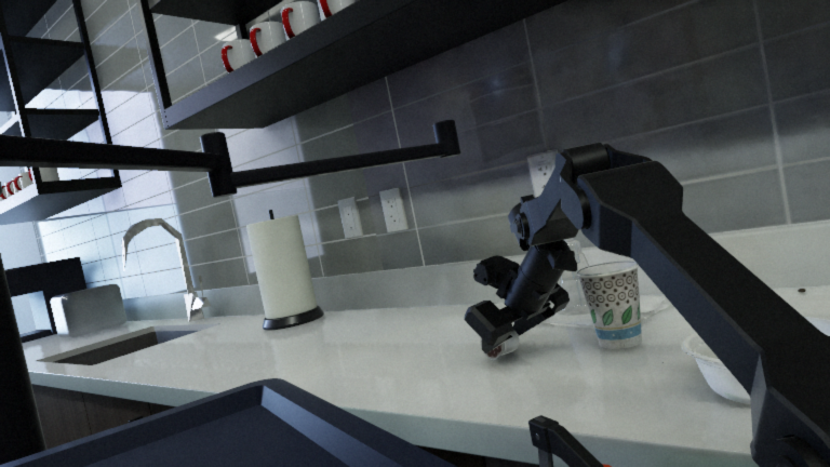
> The paper roll near <272, 259> or the paper cup near <605, 301> bigger?
Options: the paper cup | the paper roll
the paper roll
> Wider than 200 millimeters? I mean the paper roll near <272, 259>.
Options: Yes | No
No
> Any idea how wide the paper cup near <605, 301> is?
Options: 134 millimeters | 71 millimeters | 254 millimeters
71 millimeters
> Which of the paper roll near <272, 259> and the paper cup near <605, 301> is at the front, depth-wise?
Options: the paper cup | the paper roll
the paper cup
> What is the distance between the paper cup near <605, 301> and the paper roll near <272, 259>, measured point to point?
Options: 1002 millimeters | 493 millimeters
1002 millimeters
